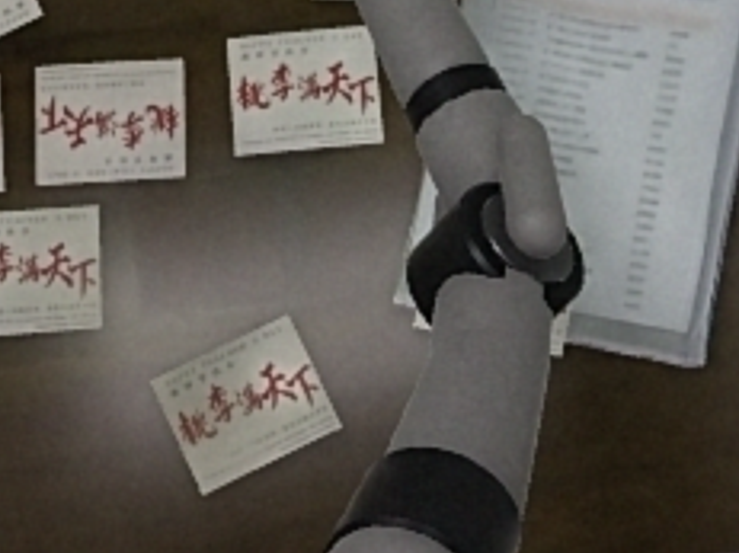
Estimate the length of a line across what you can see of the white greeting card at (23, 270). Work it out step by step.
True size ≈ 8.8 cm
Endpoints: (19, 211), (28, 332)
Size in the image = √((28 - 19)² + (332 - 211)²) = 121 px
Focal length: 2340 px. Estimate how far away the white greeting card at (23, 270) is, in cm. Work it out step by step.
Depth = focal length · true size / size in the image = 2340 · 8.8 / 121 = 170.2 cm
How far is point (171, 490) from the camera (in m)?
1.647
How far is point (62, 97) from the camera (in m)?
1.714
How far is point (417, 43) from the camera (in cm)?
142.6
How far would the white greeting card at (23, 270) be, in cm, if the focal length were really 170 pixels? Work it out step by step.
Depth = focal length · true size / size in the image = 170 · 8.8 / 121 = 12.4 cm
